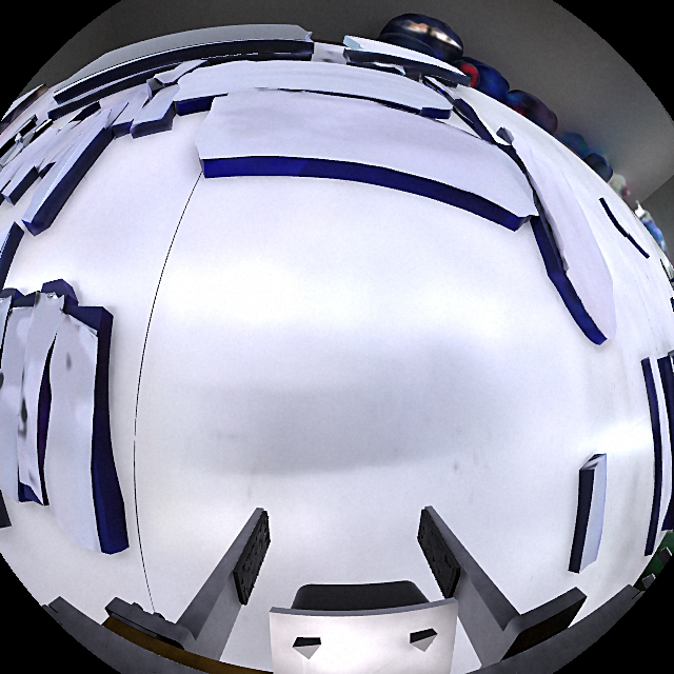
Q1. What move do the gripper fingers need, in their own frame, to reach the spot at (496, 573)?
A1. right 7 inches / down 6 inches / forward 3 inches

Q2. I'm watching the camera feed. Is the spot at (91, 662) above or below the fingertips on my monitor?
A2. below

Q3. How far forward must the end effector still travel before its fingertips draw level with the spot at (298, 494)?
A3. 3 inches

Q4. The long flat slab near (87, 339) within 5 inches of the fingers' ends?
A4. no

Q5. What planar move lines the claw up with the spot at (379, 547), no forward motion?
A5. right 1 inch / down 3 inches

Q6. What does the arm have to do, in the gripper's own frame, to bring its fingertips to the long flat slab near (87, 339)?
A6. left 8 inches / up 4 inches / forward 1 inch

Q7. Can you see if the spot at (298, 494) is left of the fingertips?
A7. yes

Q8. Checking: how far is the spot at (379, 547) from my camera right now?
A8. 7 inches

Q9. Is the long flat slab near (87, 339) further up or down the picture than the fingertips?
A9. up

